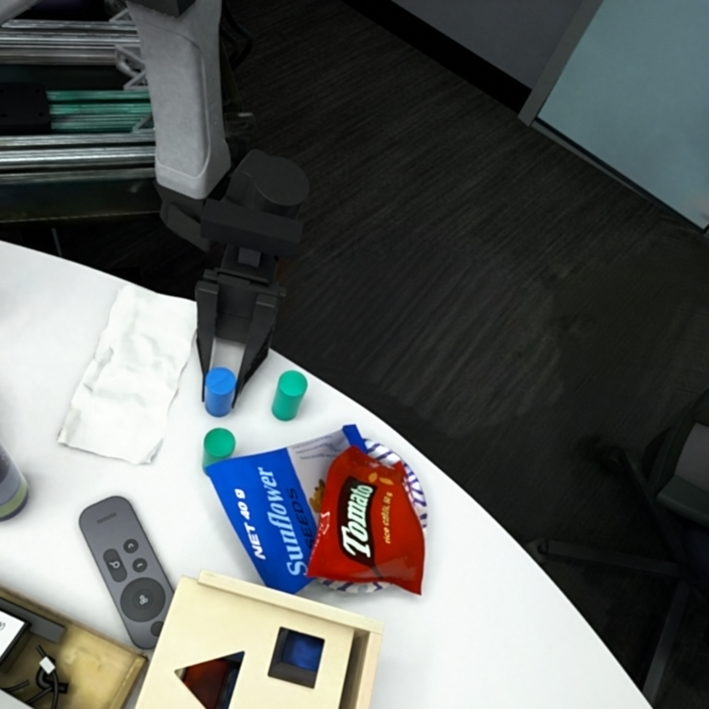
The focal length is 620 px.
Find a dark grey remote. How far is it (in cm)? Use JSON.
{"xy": [136, 555], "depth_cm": 56.8}
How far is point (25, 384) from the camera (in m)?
0.625
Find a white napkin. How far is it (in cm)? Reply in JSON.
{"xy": [139, 367], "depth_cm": 65.4}
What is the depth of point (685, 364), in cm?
188.9
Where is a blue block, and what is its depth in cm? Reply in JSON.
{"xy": [218, 377], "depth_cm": 60.2}
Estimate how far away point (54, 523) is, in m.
0.573
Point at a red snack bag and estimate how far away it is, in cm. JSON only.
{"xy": [371, 519], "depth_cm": 53.5}
